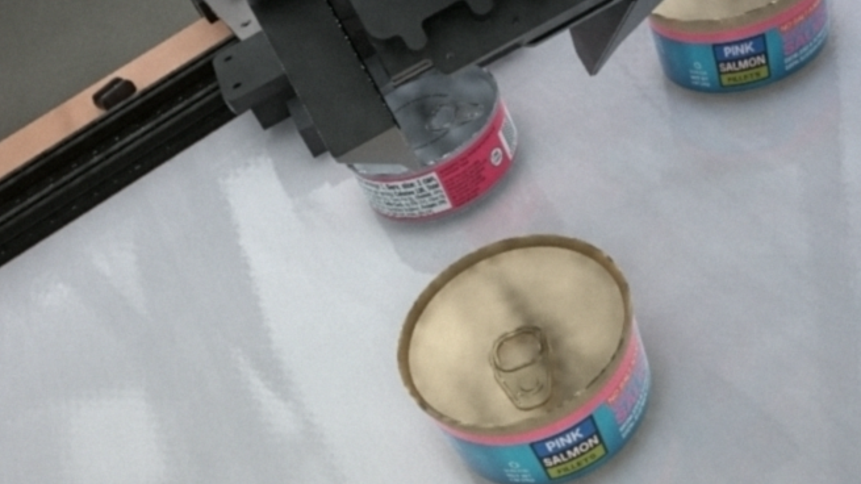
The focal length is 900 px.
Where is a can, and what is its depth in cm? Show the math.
Location: (487, 153)
Opposite edges: (376, 212), (505, 109)
Span in pixels = sqrt((505 - 376)^2 + (212 - 109)^2) = 165 px
Physical span: about 8.1 cm
Depth = focal length * physical span / span in pixels = 900 * 8.1 / 165 = 44.2 cm
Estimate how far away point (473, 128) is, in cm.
42.3
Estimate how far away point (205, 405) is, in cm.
40.6
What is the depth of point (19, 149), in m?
0.68
